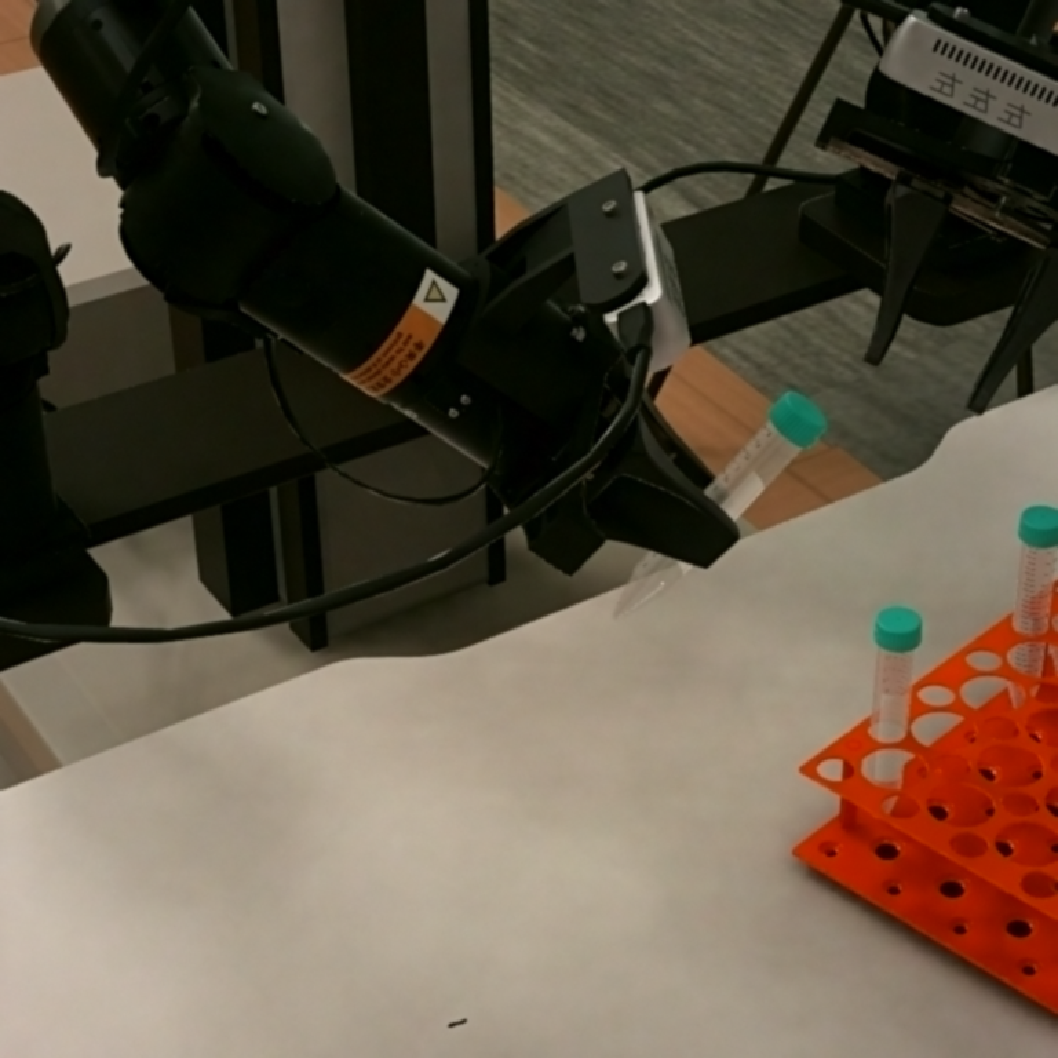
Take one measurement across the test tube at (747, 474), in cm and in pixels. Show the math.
Physical span ≈ 3.8 cm
Edges: (719, 506), (783, 436)
Span in the image = √((783 - 719)² + (506 - 436)²) = 95 px
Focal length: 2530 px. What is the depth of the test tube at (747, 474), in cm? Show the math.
Distance from the camera = focal length × physical span / span in the image = 2530 × 3.8 / 95 = 101.2 cm
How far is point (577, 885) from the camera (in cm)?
114.4
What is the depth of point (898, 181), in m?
1.02
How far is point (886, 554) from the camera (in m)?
1.35
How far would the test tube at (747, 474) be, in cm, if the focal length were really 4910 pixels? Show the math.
Distance from the camera = focal length × physical span / span in the image = 4910 × 3.8 / 95 = 196.4 cm
